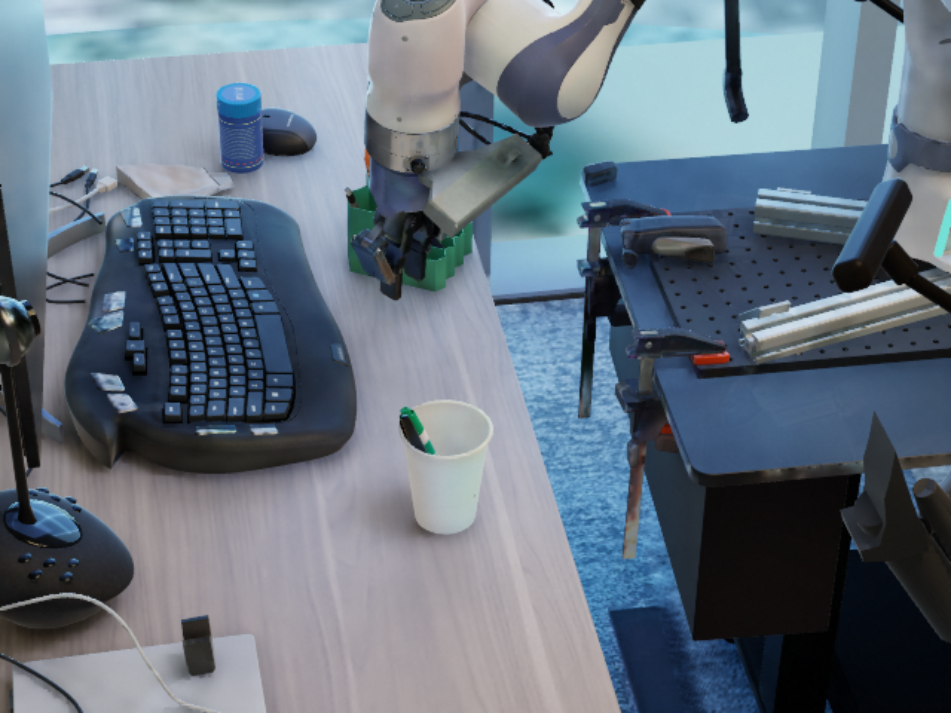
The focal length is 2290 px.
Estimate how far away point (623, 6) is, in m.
2.056
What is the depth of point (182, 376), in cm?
232.9
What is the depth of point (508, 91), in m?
2.054
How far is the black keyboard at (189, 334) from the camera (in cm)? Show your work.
True span ≈ 27.4 cm
Endpoints: (82, 334), (341, 334)
Span in pixels = 341 − 82 = 259 px
Distance = focal length × true span / span in pixels = 2290 × 27.4 / 259 = 242.3 cm
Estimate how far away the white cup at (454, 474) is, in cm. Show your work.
True span ≈ 12.8 cm
Endpoints: (440, 399), (465, 528)
Span in pixels = √((465 − 440)² + (528 − 399)²) = 131 px
Distance = focal length × true span / span in pixels = 2290 × 12.8 / 131 = 223.8 cm
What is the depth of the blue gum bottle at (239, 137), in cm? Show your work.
True span ≈ 10.8 cm
Endpoints: (237, 83), (241, 173)
Span in pixels = √((241 − 237)² + (173 − 83)²) = 90 px
Distance = focal length × true span / span in pixels = 2290 × 10.8 / 90 = 274.8 cm
